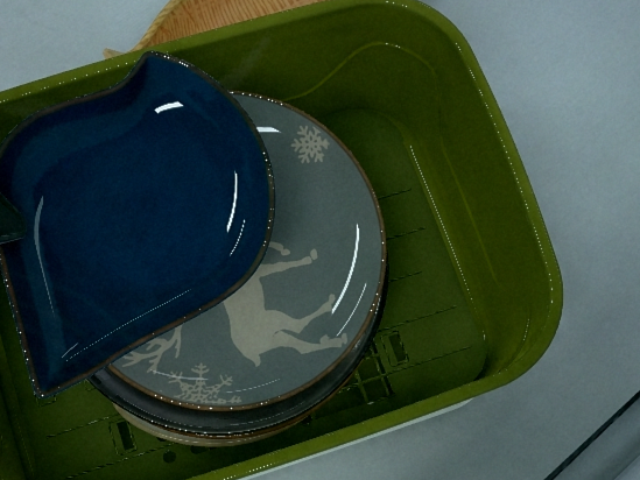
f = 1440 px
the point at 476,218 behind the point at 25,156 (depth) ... 15.1 centimetres
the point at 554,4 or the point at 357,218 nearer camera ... The point at 357,218
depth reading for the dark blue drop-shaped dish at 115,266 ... 86.0 centimetres
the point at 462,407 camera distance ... 104.0 centimetres
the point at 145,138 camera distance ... 88.6 centimetres
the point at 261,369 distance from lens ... 94.9 centimetres
